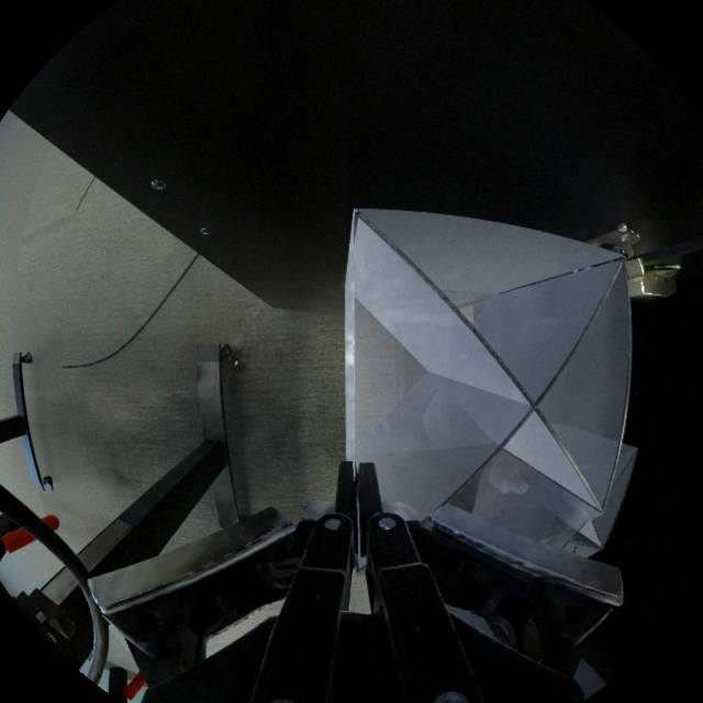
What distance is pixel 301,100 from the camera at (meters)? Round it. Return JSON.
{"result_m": 0.07}
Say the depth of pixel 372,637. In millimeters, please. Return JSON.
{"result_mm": 38}
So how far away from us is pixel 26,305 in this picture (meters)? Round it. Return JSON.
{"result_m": 0.70}
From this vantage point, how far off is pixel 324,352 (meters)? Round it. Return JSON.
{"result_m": 0.82}
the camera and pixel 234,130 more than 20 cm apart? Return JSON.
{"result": false}
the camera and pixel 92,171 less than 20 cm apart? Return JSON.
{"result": true}
